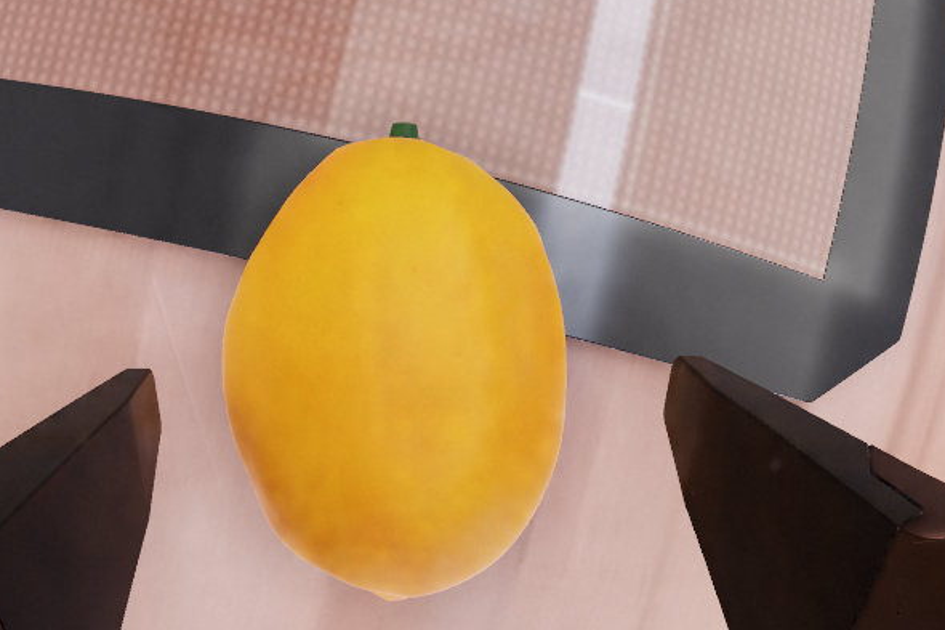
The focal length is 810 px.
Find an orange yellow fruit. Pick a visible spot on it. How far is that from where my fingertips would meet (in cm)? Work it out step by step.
Where the fingertips would meet: pixel (414, 402), depth ≈ 11.2 cm
Orange yellow fruit: pixel (364, 329), depth ≈ 9.6 cm
Ahead = object depth - fingertip depth = 9.6 - 11.2 = -1.6 cm
Right of the fingertips ≈ -0.7 cm
Down from the fingertips ≈ -0.9 cm
Distance = √(ahead² + right² + down²) = √((-1.6)² + (-0.7)² + (-0.9)²) = 2.0 cm
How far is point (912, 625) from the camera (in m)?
0.058
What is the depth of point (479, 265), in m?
0.097
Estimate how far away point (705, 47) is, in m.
0.135
